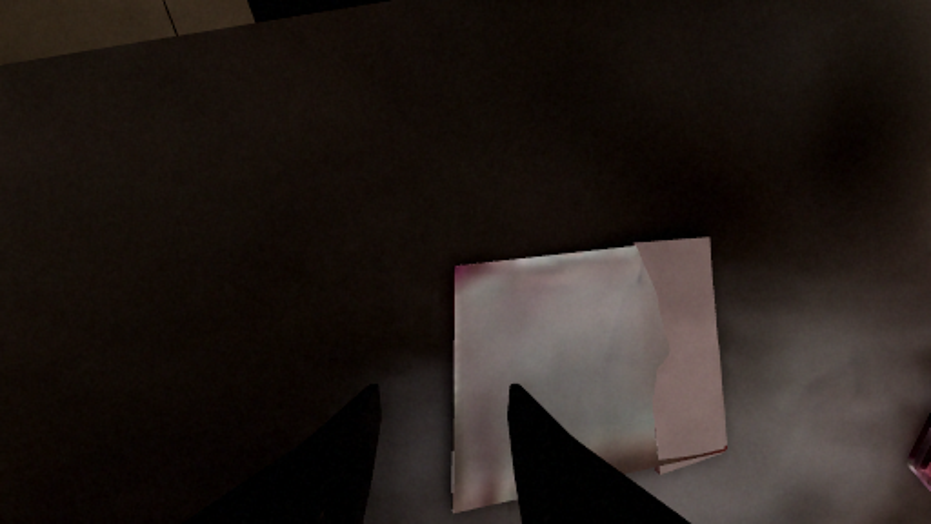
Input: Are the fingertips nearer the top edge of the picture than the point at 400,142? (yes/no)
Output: No.
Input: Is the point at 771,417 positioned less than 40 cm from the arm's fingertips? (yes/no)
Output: Yes.
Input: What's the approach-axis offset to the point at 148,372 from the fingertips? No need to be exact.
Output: 3 cm.
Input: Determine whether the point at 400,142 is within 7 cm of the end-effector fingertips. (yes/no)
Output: No.
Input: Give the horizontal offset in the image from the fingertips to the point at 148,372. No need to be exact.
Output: Left: 13 cm.
